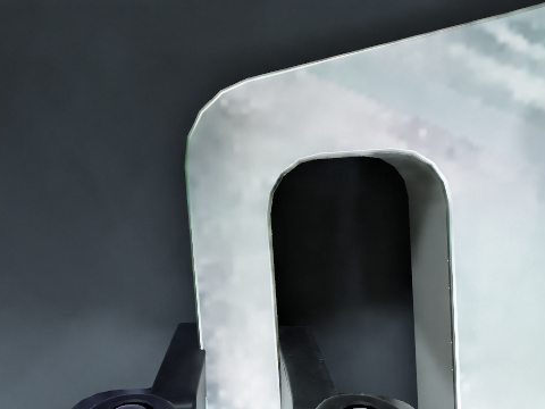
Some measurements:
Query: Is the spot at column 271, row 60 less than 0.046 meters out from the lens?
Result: No
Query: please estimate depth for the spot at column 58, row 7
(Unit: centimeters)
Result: 10.3 centimeters
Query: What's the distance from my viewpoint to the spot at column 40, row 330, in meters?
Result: 0.108 meters
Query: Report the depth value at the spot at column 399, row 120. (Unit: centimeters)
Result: 8.5 centimeters
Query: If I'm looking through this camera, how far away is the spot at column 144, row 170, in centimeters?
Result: 10.7 centimeters
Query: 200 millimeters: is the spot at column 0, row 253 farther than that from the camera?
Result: No
